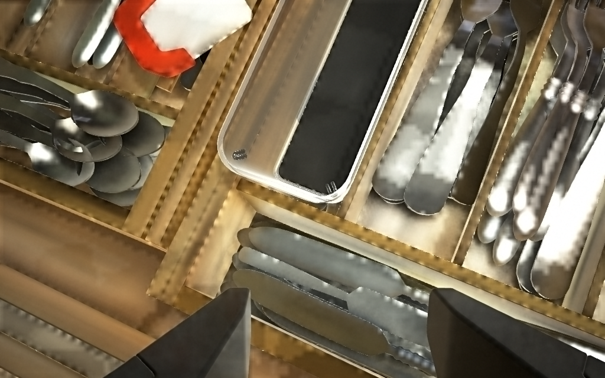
[INFO] the silverware utensil seen at x=453, y=136 left or right of hand: right
[INFO] the silverware knife seen at x=358, y=333 alignment move from the gripper's centerline (meters): right by 0.029, down by 0.113
[INFO] pixel x=396, y=98 side relative to gripper (left/right): right
[INFO] gripper tip distance to the rectangular holder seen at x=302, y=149 (meters): 0.243
[INFO] the silverware utensil seen at x=453, y=136 distance from lens (meters): 0.342
[INFO] hand lateral shift for pixel x=589, y=300 (meters): right by 0.140
